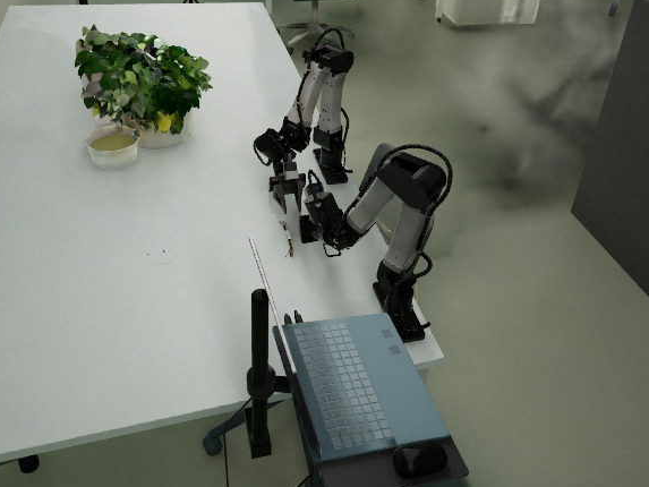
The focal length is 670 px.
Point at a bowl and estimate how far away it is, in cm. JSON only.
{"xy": [119, 156], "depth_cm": 202.7}
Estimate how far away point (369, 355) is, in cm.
130.2
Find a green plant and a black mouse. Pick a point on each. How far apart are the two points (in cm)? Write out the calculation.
Green plant: pixel (172, 86), depth ~ 201.3 cm
Black mouse: pixel (426, 456), depth ~ 109.5 cm
Offset in the image plane ~ 98.8 cm
Depth offset = 201.3 - 109.5 = 91.8 cm
Distance = sqrt(offset in the image plane**2 + depth offset**2) = sqrt(98.8**2 + 91.8**2) = 134.9 cm
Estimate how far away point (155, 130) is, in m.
2.04
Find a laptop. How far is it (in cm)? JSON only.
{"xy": [357, 410], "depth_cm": 118.2}
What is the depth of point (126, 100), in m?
1.94
